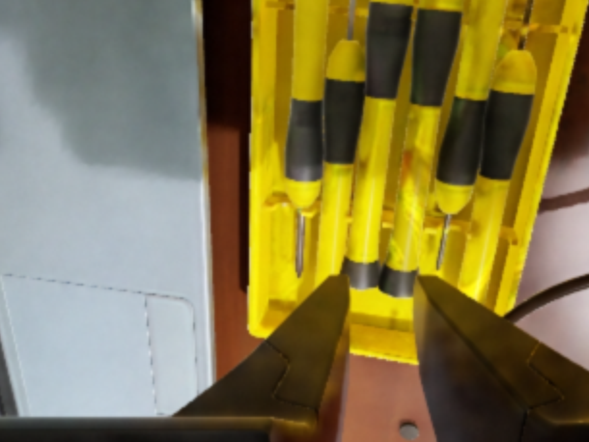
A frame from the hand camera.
the spot at pixel x=170, y=130 distance from the yellow screwdriver seen at x=394, y=22 (millimeters):
62
the yellow screwdriver seen at x=394, y=22 camera distance (millimeters):
127
the spot at pixel x=118, y=49 depth from viewpoint (millimeters):
138
the spot at pixel x=532, y=128 depth from viewpoint (millimeters):
139
depth at the spot at pixel x=85, y=383 (millimeters):
181
